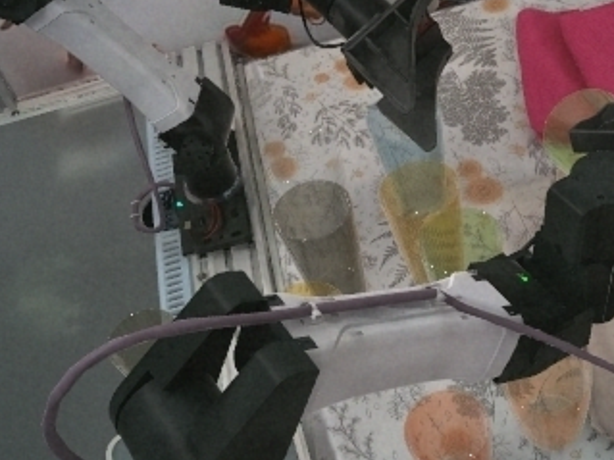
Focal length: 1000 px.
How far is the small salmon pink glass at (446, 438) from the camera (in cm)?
93.0
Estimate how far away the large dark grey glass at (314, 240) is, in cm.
102.7
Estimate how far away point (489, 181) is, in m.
1.22
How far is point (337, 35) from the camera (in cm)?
154.2
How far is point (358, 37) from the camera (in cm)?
92.1
